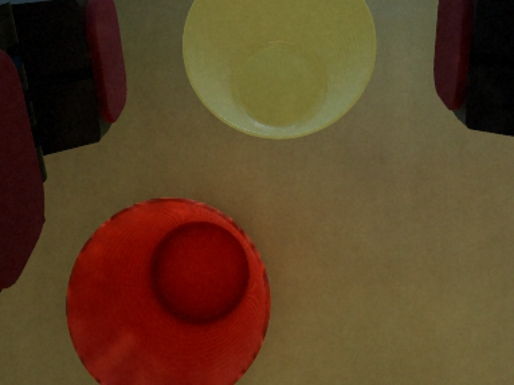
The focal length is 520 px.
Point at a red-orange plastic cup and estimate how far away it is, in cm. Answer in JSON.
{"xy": [211, 318], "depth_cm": 26.7}
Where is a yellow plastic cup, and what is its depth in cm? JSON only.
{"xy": [277, 30], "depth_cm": 27.4}
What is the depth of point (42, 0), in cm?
12.3
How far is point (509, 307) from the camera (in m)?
0.266
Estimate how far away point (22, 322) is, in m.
0.274
